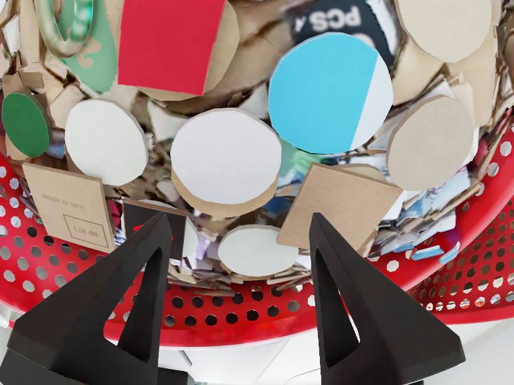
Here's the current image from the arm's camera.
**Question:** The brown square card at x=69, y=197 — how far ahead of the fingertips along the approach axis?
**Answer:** Along the tool axis, the brown square card at x=69, y=197 sits beyond the tool tip by 2.9 centimetres.

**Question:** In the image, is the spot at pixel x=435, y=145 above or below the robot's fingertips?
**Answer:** The spot at pixel x=435, y=145 appears above the robot's fingertips in the image.

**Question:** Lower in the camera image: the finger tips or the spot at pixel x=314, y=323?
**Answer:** The spot at pixel x=314, y=323 is lower in the camera image.

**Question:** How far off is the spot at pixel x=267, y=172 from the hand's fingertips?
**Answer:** The Euclidean distance from the gripper fingertips to the spot at pixel x=267, y=172 is 3.1 centimetres.

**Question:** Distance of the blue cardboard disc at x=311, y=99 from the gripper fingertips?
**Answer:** From the end effector fingertips to the blue cardboard disc at x=311, y=99 it is 6.1 centimetres.

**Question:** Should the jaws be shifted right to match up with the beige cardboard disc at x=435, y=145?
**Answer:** Yes.

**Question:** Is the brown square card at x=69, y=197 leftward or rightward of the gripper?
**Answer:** Relative to my fingers, the brown square card at x=69, y=197 is on my left.

